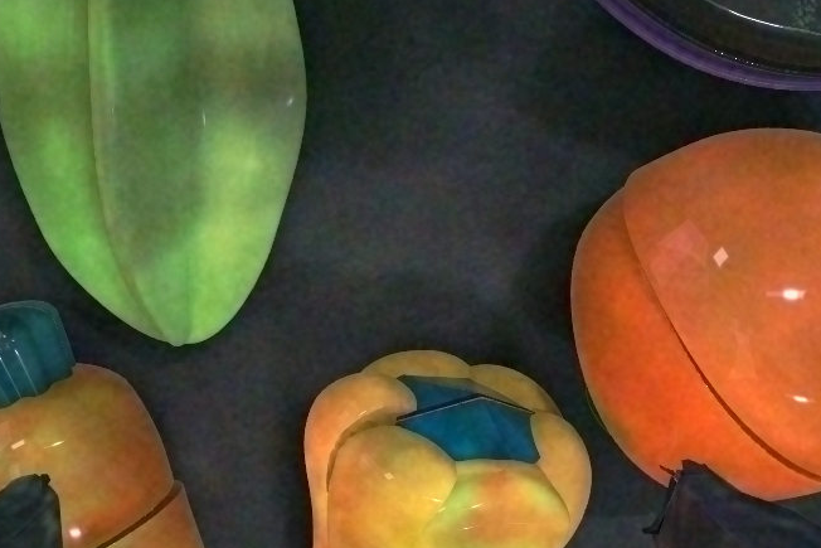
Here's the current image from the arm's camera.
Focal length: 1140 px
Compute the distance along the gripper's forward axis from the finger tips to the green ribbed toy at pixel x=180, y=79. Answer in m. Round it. 0.08 m
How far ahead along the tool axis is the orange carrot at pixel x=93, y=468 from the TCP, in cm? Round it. 5 cm
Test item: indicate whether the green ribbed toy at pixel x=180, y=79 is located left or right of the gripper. left
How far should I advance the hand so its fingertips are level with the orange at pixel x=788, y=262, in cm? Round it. 5 cm
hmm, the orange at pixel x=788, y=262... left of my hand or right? right
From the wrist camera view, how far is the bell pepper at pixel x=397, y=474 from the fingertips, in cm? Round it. 6 cm
